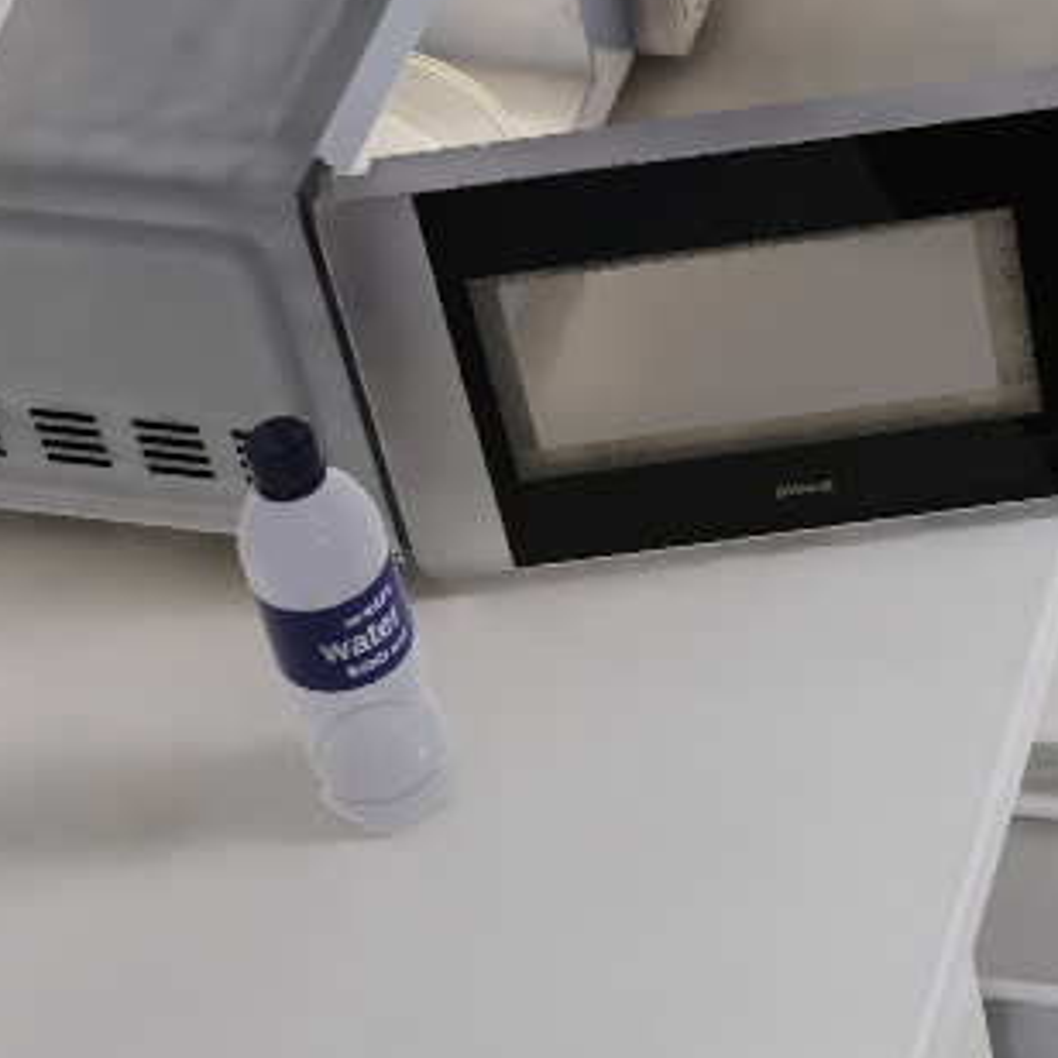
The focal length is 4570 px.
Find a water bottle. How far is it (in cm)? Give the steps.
Position in the image: (324, 551)
Endpoints: (282, 674), (414, 629)
Size in pixels = sqrt((414 - 282)^2 + (674 - 629)^2) = 139 px
Actual size ≈ 5.9 cm
Depth = focal length * actual size / size in pixels = 4570 * 5.9 / 139 = 194.0 cm
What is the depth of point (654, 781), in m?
2.028
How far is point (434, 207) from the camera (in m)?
1.943
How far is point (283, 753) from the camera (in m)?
2.059
